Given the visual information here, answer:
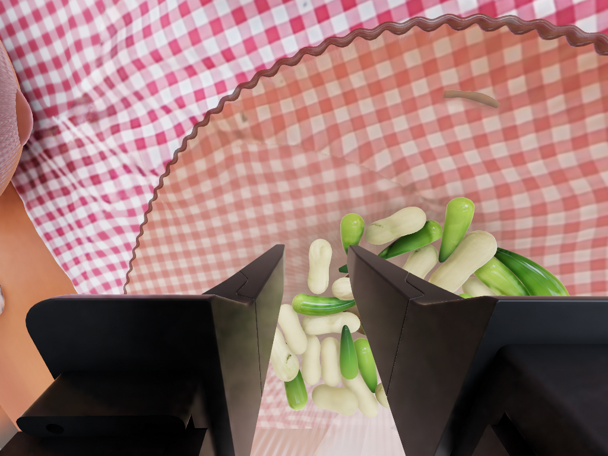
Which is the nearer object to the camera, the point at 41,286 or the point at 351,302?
the point at 351,302

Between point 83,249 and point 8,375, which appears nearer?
point 83,249

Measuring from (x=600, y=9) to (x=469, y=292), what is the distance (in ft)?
0.49

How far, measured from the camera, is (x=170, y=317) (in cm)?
3.7

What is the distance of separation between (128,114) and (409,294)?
21.8cm

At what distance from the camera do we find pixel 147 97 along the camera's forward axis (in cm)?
16.7

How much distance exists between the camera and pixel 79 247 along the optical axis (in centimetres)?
21.9

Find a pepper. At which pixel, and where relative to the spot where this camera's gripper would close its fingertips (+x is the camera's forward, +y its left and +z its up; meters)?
[526,269], offset (0.012, -0.110, -0.009)

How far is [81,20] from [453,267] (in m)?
0.29

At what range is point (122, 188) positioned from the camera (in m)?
0.20

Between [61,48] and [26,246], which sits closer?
[61,48]

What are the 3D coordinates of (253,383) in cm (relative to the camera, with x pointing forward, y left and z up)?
(6.3, 1.3, -4.1)

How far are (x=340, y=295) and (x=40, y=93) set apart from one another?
0.28m

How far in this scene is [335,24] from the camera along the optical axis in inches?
5.34

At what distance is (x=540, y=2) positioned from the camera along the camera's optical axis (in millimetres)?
116

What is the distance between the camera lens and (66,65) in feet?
0.59

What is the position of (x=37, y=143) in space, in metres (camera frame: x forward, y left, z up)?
(0.202, 0.224, 0.071)

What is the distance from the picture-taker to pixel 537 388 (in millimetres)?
34

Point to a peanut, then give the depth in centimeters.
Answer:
(412, 215), 13.3 centimeters
